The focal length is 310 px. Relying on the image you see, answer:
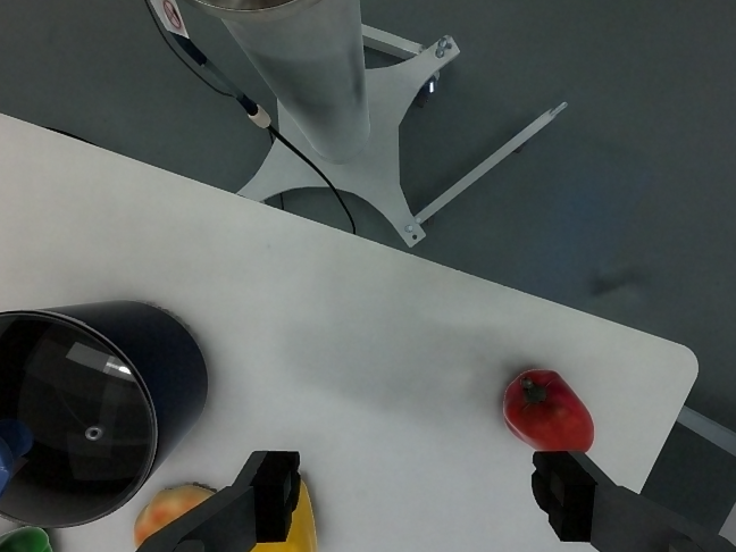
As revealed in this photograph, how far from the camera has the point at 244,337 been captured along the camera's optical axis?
0.313 metres

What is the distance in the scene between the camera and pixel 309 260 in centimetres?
30.2

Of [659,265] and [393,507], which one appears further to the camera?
[659,265]

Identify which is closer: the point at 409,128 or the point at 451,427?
the point at 451,427

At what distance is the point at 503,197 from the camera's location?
3.318 ft

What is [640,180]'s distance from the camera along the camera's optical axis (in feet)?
3.245

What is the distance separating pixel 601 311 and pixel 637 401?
2.981ft

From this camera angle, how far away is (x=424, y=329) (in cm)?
30.5

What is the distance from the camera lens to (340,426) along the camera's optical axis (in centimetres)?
31.9

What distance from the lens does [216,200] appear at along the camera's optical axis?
0.980ft

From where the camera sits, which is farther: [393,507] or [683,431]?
[683,431]

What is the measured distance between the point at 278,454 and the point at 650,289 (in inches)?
53.73

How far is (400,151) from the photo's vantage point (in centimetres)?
100.9

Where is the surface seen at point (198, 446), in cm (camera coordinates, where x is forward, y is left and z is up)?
(32.7, 17.8, -18.1)

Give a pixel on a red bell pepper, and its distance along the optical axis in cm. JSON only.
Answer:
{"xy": [557, 408], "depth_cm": 24.9}

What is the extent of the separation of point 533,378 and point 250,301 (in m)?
0.280

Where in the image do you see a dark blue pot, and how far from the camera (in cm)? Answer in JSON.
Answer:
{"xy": [181, 371], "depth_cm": 27.0}

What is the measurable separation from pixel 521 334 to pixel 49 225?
0.472 m

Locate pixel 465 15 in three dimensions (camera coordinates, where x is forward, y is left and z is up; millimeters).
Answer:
(958, -302, 802)
